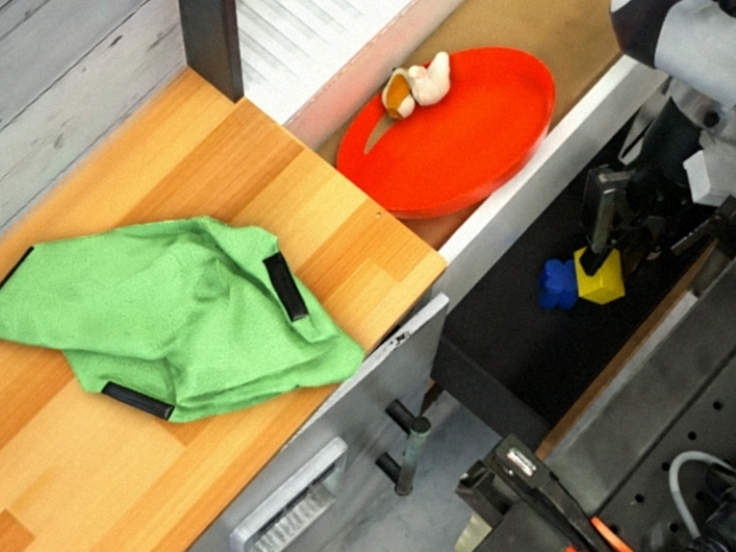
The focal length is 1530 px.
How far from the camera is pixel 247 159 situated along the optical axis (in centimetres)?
112.4

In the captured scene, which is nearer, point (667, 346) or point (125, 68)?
point (667, 346)

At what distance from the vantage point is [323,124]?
1.216 metres

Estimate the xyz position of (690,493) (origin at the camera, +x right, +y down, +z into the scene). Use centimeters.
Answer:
(18.8, 12.7, 89.3)

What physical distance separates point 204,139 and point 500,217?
0.751 ft

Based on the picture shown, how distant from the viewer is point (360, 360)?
1.058 meters

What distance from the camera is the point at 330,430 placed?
1133 millimetres

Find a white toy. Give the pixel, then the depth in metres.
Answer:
[400, 101], 1.232 metres

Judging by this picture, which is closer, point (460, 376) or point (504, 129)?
point (504, 129)

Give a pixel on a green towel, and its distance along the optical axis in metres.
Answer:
[175,361], 1.042 metres

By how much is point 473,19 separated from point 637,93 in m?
0.152

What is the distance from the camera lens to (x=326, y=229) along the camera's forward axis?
3.632 ft

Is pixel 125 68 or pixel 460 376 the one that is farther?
pixel 460 376

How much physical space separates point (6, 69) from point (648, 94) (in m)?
0.606

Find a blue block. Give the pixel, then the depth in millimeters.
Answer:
[552, 278], 1449 millimeters

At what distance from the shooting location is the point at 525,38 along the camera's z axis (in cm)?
127.9

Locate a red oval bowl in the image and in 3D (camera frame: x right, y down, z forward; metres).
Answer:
(501, 115), at (0.104, -0.126, 1.198)

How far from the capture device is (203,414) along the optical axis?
1050mm

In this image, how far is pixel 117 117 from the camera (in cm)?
111.4

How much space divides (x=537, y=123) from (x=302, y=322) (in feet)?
0.850

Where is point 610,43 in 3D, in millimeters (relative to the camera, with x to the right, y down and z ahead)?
(203, -195, 1278)
